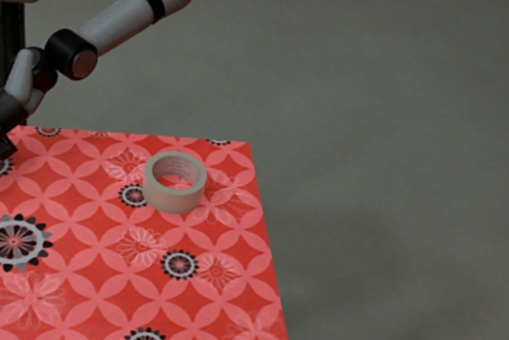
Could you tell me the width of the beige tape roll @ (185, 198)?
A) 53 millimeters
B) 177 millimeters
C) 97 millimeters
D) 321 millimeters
C)
